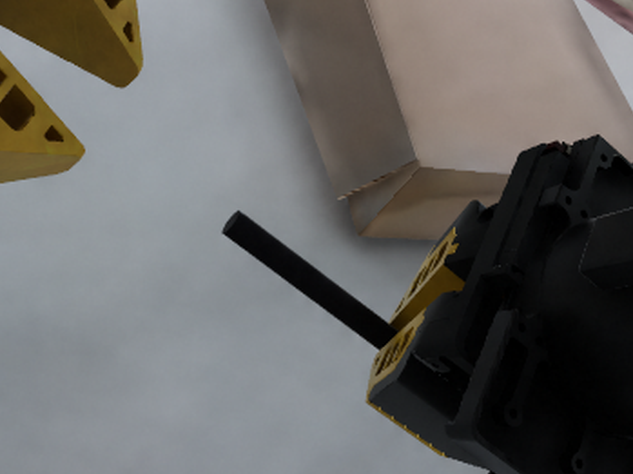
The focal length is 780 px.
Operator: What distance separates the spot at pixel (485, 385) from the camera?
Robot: Close to 18.6 cm.
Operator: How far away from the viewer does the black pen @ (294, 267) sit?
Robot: Looks like 27.0 cm.
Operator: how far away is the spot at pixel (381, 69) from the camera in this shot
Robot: Its depth is about 44.1 cm.
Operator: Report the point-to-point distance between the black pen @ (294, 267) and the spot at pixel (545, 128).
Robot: Roughly 25.8 cm in a straight line.
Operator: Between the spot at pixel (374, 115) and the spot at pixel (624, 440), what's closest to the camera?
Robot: The spot at pixel (624, 440), by the look of it.
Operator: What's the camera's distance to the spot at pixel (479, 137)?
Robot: I'd say 44.3 cm.
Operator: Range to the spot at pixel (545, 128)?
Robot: Around 47.2 cm.
